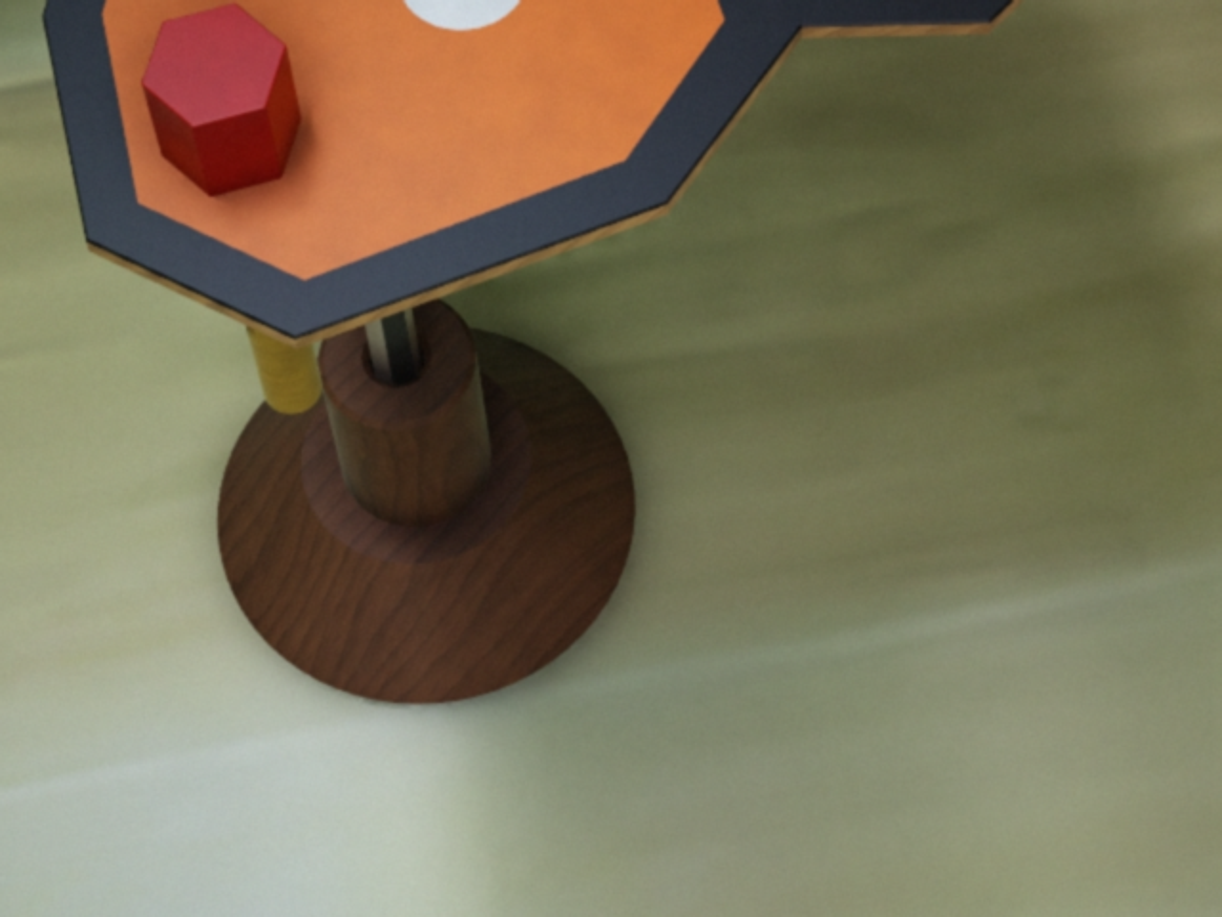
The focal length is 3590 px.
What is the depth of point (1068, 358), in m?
0.651
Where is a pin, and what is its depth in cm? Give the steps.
Position in the image: (195, 83)
Endpoints: (200, 11), (246, 186)
Span in pixels = √((246 − 200)² + (186 − 11)²) = 181 px
True span ≈ 2.1 cm
Depth = focal length × true span / span in pixels = 3590 × 2.1 / 181 = 41.7 cm
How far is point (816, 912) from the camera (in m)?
0.607
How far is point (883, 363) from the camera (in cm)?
65.2
